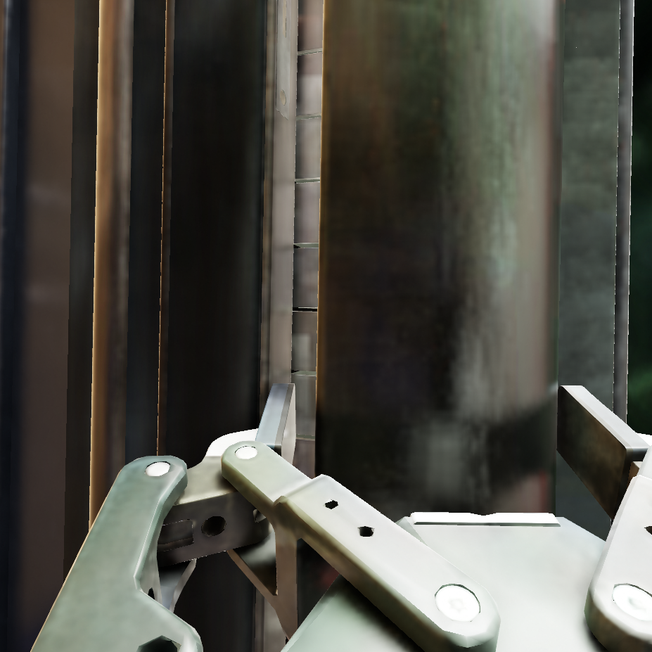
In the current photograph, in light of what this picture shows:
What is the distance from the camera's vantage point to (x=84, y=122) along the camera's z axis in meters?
0.176

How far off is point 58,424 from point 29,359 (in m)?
0.113

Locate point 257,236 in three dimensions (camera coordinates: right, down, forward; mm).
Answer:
(-22, -29, 154)

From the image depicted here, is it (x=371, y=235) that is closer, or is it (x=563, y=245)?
(x=371, y=235)

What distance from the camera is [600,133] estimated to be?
1.316ft

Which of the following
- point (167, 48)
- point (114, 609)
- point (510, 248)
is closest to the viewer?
point (114, 609)

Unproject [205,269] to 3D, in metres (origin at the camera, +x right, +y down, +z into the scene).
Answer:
(-0.040, -0.019, 0.159)

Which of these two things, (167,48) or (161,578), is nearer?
(161,578)

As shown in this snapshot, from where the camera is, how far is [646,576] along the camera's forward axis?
71mm

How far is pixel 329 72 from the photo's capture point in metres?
0.133

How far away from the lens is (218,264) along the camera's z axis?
0.516 ft

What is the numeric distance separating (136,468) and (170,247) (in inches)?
3.29

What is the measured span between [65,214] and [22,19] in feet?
1.067

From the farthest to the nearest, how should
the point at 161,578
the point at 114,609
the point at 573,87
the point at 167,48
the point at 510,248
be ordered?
the point at 573,87, the point at 167,48, the point at 510,248, the point at 161,578, the point at 114,609

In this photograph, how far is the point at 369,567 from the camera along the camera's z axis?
7.3 centimetres

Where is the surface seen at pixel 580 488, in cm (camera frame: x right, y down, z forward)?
(22.2, 14.1, 41.1)

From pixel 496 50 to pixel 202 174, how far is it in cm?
9.7

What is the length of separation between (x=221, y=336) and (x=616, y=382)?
37.9 centimetres

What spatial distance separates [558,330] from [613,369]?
31.6 cm

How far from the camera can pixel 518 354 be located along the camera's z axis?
130 millimetres

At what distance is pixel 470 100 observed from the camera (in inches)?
4.91

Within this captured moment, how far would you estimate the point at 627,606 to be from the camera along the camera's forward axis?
6.7 cm

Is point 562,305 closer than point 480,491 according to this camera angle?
No
